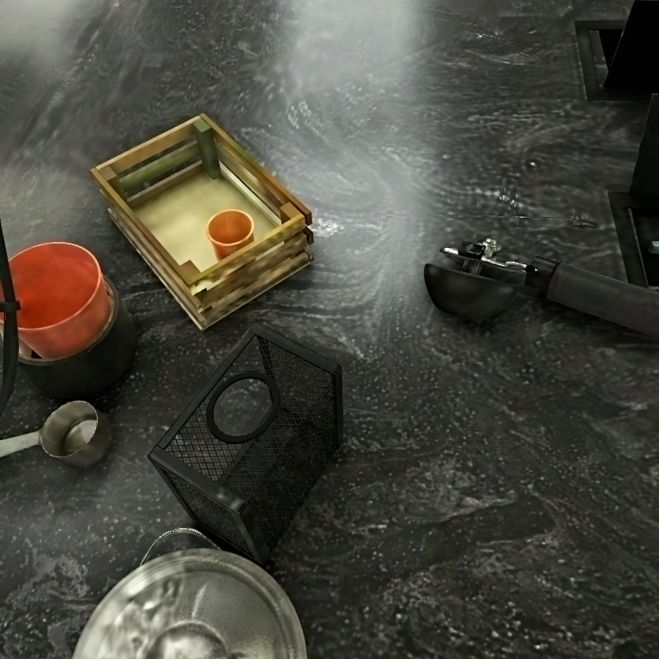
So how far away from us is the light wooden box located at (165,230) in this picture?
[a] 1106 mm
[b] 566 mm
b
Report the point-to-point distance between the black open frame box located at (257,550) and the dark grey tape roll located at (97,360).
[a] 182 mm
[b] 295 mm
a
Any idea how far the light wooden box located at (165,230) is from the silver measuring cup located at (85,431)?
[a] 194 mm
[b] 106 mm
a
